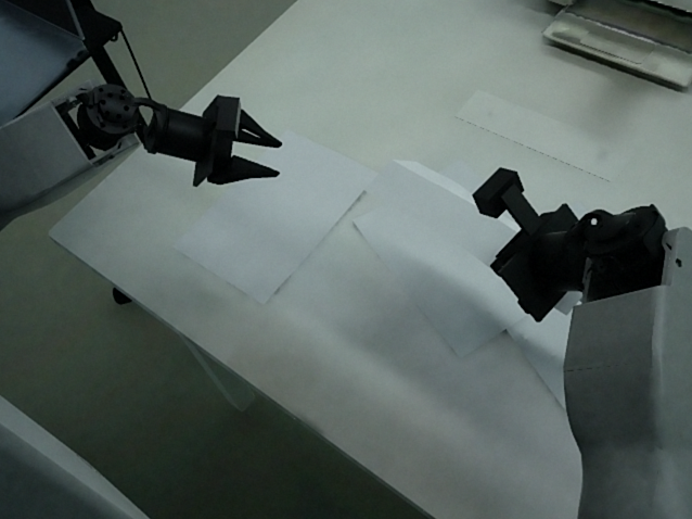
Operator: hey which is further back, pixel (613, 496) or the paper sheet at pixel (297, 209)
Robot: the paper sheet at pixel (297, 209)
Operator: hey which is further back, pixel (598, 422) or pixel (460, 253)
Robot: pixel (460, 253)
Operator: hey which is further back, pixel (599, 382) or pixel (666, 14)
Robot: pixel (666, 14)
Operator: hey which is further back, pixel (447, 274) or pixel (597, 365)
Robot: pixel (447, 274)
